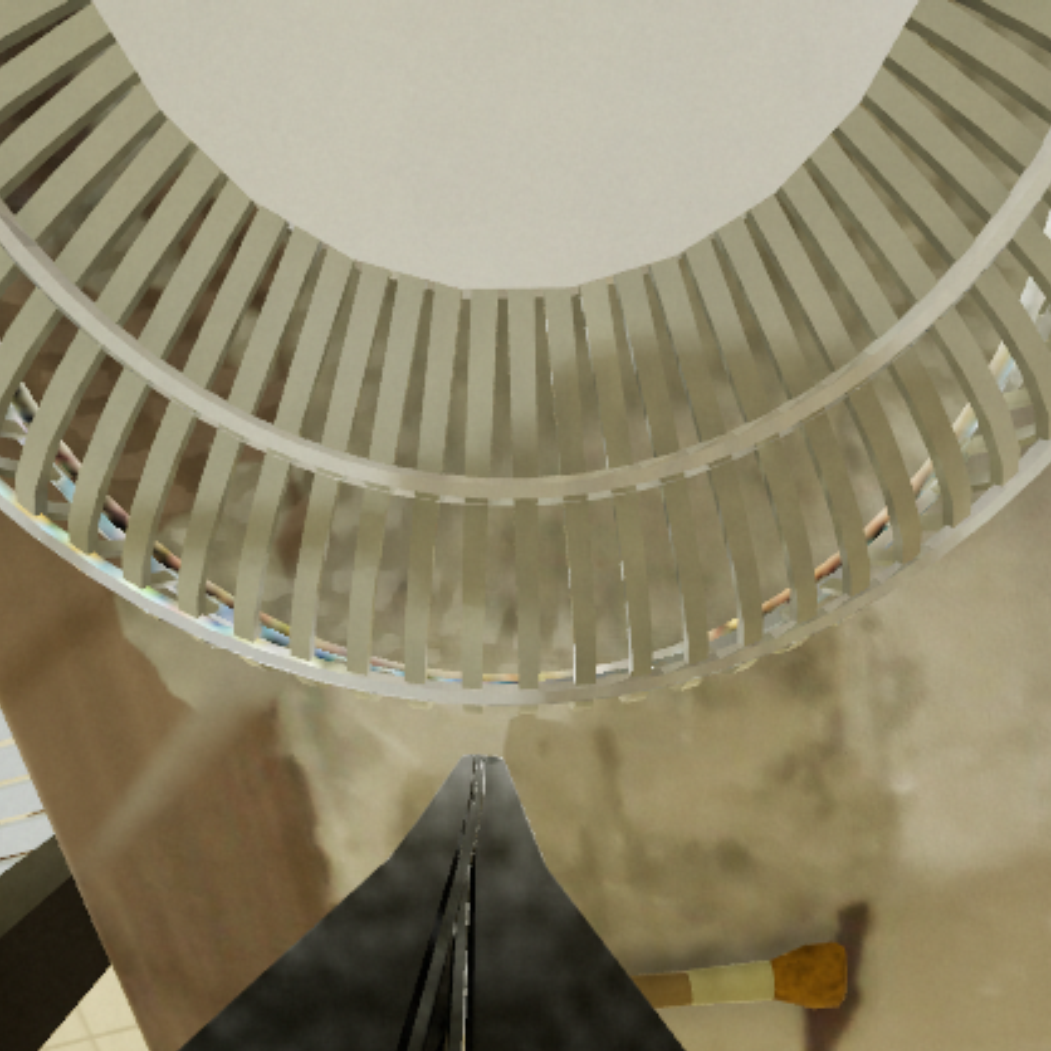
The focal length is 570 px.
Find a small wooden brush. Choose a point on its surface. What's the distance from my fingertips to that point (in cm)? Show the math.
Where the fingertips would meet: at (476, 791), depth ≈ 9.7 cm
Small wooden brush: at (823, 966), depth ≈ 12.9 cm
Forward = object depth - fingertip depth = 12.9 - 9.7 = 3.2 cm
Right of the fingertips ≈ 7.6 cm
Down from the fingertips ≈ 5.0 cm
Distance = sqrt(forward^2 + right^2 + down^2) = sqrt(3.2^2 + 7.6^2 + 5.0^2) = 9.6 cm
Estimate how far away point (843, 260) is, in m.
0.06
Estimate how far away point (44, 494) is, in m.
0.07
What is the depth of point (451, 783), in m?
0.08
